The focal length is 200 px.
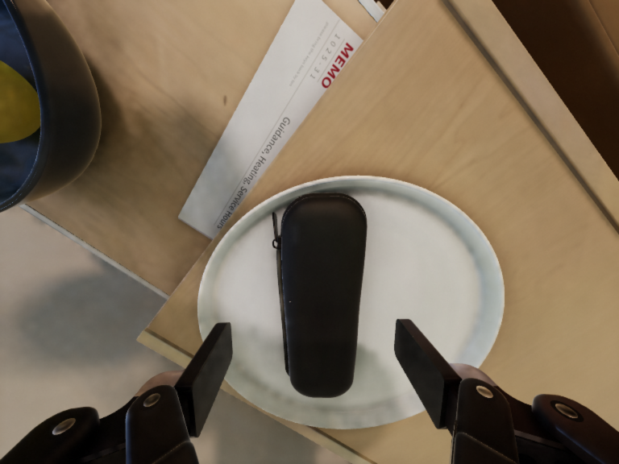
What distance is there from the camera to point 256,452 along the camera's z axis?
11.60 inches

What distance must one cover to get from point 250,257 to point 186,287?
0.076 meters

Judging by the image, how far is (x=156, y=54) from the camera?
0.547 feet

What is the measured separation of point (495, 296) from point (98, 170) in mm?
381

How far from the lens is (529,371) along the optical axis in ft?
0.720

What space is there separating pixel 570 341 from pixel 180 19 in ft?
1.530

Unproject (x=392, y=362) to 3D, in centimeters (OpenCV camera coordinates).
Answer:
(8.6, 13.5, 20.8)

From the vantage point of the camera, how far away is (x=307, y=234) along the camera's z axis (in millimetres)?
129

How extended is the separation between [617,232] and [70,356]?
0.573m

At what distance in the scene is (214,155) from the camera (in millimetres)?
187

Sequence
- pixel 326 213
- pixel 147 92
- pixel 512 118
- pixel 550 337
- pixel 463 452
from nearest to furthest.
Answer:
pixel 463 452 → pixel 326 213 → pixel 512 118 → pixel 147 92 → pixel 550 337

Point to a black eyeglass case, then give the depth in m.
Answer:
(317, 234), 0.129 m

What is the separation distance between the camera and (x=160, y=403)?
58 mm

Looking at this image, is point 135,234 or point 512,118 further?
point 135,234

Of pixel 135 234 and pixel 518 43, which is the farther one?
pixel 135 234

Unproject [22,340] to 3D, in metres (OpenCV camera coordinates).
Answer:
(-0.323, 0.122, 0.227)

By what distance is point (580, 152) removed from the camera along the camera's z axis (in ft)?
0.487

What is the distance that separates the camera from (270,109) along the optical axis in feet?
0.573
